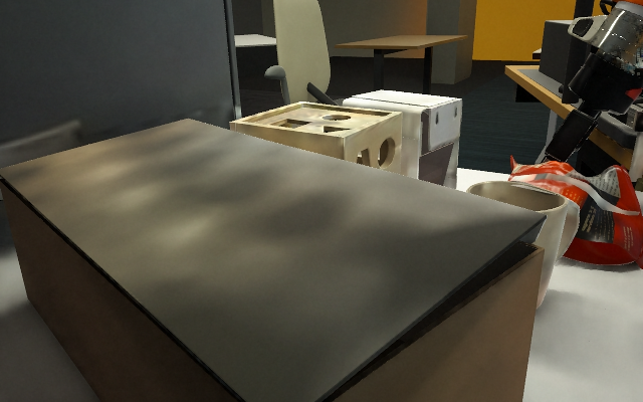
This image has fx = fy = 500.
the surface at (x=399, y=392) to the surface at (x=594, y=43) straight line - 0.559 meters
farther from viewpoint the surface at (x=558, y=349) vs the surface at (x=99, y=379) - The surface at (x=558, y=349)
farther object (the surface at (x=399, y=392) | the surface at (x=510, y=191)) - The surface at (x=510, y=191)
d(the surface at (x=510, y=191), the surface at (x=124, y=335)) - 0.351 meters
depth of the surface at (x=243, y=285) - 0.237 meters
the surface at (x=594, y=43) compared to the surface at (x=124, y=335), nearer - The surface at (x=124, y=335)
